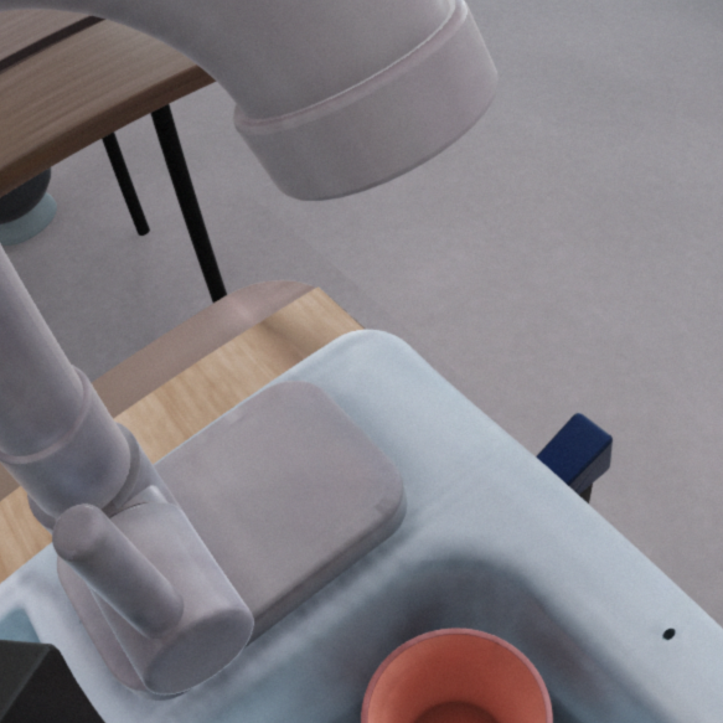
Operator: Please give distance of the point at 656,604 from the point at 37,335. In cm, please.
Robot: About 14.6cm
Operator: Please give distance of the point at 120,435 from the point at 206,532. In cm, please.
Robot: About 4.4cm
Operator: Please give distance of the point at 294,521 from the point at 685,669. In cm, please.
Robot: About 10.0cm
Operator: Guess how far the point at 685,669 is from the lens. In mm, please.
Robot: About 145mm
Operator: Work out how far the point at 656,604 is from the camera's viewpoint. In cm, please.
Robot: About 15.6cm
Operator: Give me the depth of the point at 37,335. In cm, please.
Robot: About 10.8cm
